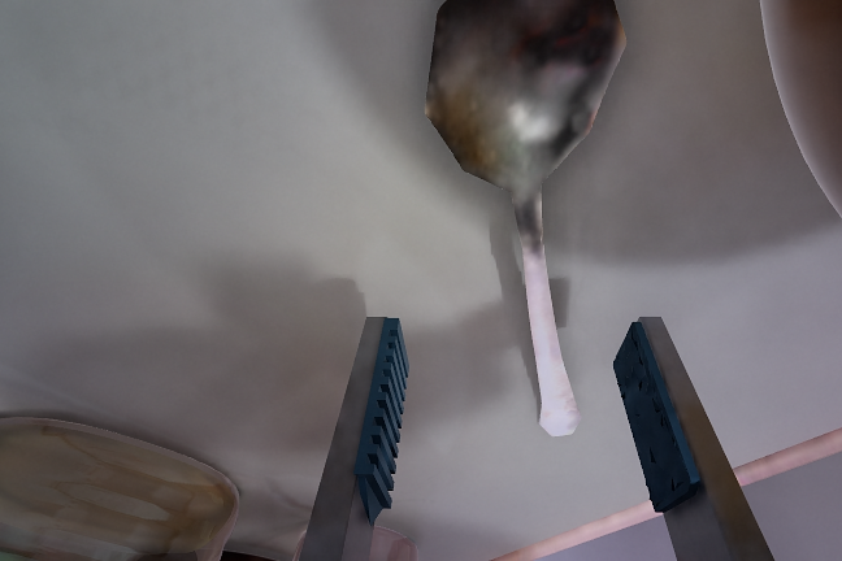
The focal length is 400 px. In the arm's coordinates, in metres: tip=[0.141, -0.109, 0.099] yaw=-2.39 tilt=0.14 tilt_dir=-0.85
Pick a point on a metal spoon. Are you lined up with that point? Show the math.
Metal spoon: pixel (486, 88)
Where the gripper would land: (504, 286)
Offset right in the picture ≈ -0.009 m
Offset up in the picture ≈ 0.064 m
Picture right, in the arm's axes = (cos(yaw), sin(yaw)) = (cos(-2.39), sin(-2.39)) = (-0.731, -0.683)
Picture up, in the arm's axes = (-sin(yaw), cos(yaw)) = (0.683, -0.731)
Move = offset right · picture right + offset up · picture up = -0.009 · (-0.731, -0.683) + 0.064 · (0.683, -0.731) = (0.050, -0.041) m
Target = tip + move = (0.141, -0.109) + (0.050, -0.041) = (0.191, -0.150) m
Distance to move = √(0.050² + (-0.041)²) = 0.065 m
Lined up (within 0.02 m)? 0.065 ≥ 0.02, so no
